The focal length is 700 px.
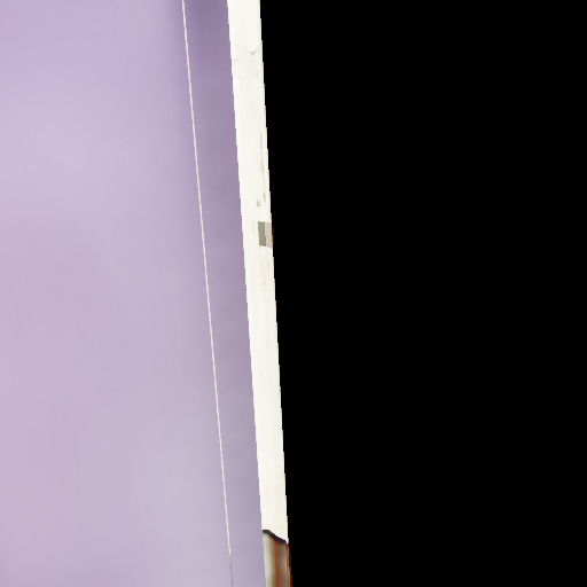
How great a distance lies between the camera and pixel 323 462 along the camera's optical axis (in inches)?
19.89

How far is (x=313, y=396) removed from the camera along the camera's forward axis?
48.8 centimetres

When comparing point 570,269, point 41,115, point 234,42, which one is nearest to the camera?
point 41,115

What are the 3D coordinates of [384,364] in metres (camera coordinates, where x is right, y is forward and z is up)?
(0.064, 0.497, -0.050)

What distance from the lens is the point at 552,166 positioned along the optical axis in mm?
491

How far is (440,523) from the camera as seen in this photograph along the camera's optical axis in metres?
0.55

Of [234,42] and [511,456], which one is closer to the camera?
[234,42]

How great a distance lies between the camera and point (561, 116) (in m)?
0.48

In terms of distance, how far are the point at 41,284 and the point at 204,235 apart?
0.11m

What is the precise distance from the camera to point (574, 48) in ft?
1.55

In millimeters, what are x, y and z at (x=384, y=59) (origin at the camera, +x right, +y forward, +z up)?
(57, 437, 145)

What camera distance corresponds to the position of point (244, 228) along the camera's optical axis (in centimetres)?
51.6

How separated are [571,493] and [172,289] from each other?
36.7 cm

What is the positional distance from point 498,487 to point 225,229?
0.30m

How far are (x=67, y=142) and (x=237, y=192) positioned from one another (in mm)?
115

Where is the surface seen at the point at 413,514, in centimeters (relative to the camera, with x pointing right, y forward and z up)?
(9.2, 54.1, -16.9)

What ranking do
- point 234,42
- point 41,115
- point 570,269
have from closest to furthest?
point 41,115 < point 234,42 < point 570,269

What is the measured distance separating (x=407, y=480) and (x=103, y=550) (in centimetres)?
23.6

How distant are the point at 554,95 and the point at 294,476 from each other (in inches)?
12.53

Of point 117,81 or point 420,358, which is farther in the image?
point 420,358

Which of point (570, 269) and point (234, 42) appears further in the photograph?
point (570, 269)

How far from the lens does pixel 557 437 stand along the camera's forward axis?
0.56 meters

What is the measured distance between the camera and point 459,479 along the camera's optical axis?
1.785ft
